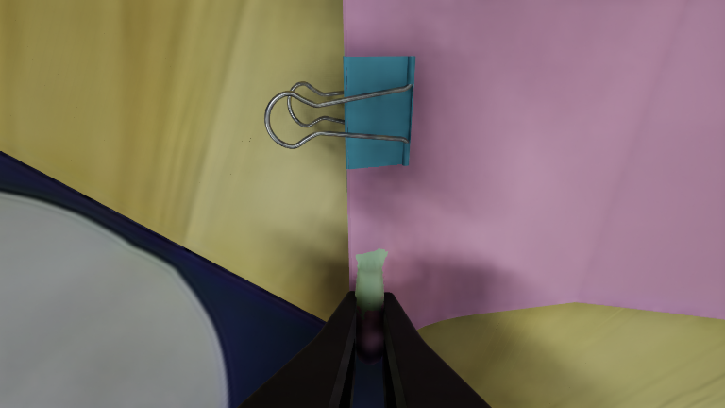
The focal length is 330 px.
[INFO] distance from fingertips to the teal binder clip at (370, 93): 0.070 meters.
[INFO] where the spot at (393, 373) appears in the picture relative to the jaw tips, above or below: Below.
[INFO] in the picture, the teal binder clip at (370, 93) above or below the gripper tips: Above.
